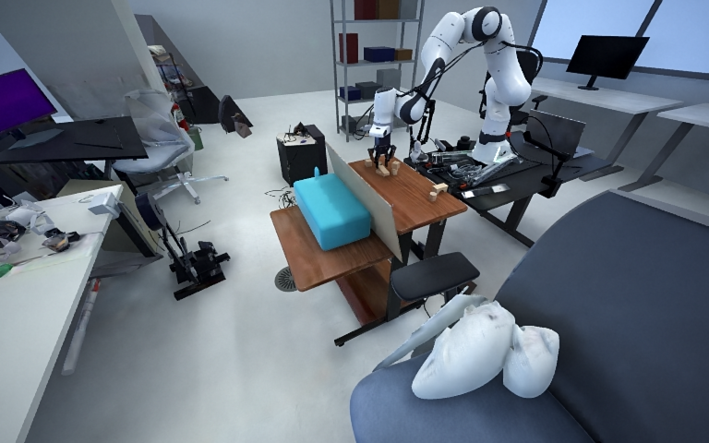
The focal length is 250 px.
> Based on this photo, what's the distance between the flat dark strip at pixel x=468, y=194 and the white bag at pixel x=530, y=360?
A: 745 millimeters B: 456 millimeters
A: 745 millimeters
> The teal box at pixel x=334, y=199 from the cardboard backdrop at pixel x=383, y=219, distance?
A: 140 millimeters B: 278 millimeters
B: 278 millimeters
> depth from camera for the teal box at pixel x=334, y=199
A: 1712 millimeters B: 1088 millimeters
B: 1088 millimeters
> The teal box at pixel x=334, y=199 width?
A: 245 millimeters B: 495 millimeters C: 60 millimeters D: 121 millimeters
A: 245 millimeters
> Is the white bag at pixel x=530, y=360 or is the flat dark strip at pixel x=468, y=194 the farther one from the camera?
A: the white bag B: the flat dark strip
B: the flat dark strip
